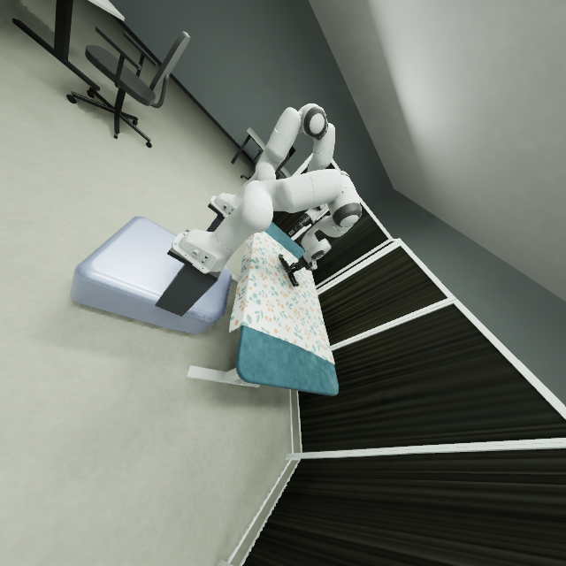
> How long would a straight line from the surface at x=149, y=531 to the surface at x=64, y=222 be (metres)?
The distance from the surface at x=149, y=531 to the surface at x=64, y=222 is 1.689 m.
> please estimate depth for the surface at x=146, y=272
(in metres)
From where the picture was taken, the surface at x=146, y=272 is about 0.928 m away.
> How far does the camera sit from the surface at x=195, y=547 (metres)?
The surface at x=195, y=547 sits 0.777 m from the camera.
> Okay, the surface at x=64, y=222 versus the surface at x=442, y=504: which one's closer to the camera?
Of the surface at x=64, y=222 and the surface at x=442, y=504, the lower depth value goes to the surface at x=442, y=504.
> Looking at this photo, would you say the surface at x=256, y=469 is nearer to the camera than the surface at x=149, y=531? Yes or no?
no
